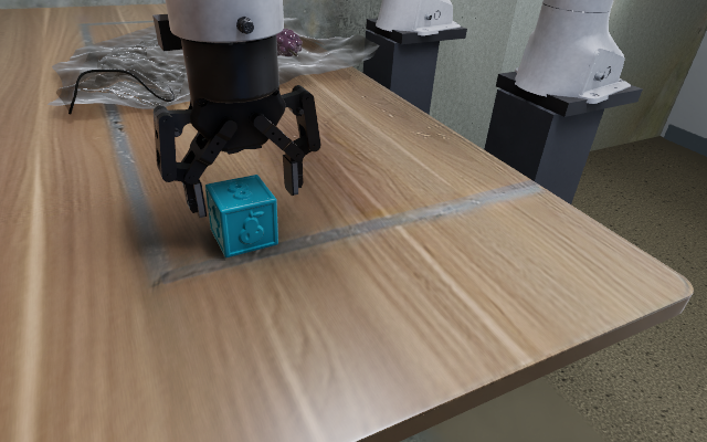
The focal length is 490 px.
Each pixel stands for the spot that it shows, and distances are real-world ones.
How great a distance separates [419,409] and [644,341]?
155.3cm

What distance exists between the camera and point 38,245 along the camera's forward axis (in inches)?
18.67

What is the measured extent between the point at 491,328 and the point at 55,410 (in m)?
0.33

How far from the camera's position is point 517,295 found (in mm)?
451

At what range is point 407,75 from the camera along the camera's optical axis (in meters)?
1.27

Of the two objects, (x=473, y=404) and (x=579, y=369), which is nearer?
(x=473, y=404)

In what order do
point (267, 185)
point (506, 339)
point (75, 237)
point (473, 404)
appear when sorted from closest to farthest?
1. point (473, 404)
2. point (506, 339)
3. point (75, 237)
4. point (267, 185)

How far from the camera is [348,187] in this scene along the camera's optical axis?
0.60 m

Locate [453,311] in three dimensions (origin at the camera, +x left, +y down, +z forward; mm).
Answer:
(-87, 78, 429)

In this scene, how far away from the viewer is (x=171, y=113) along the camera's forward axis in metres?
0.40

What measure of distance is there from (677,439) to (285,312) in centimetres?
136.6

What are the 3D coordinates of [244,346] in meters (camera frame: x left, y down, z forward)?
(0.085, 0.098, 0.384)

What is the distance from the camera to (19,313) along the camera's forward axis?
0.40m

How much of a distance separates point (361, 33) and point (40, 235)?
1512mm

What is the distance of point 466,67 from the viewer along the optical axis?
2090 mm

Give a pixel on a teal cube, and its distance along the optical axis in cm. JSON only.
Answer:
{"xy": [253, 228], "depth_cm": 46.6}

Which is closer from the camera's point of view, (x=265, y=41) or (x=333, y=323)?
(x=265, y=41)

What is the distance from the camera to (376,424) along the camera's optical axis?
1.093 feet
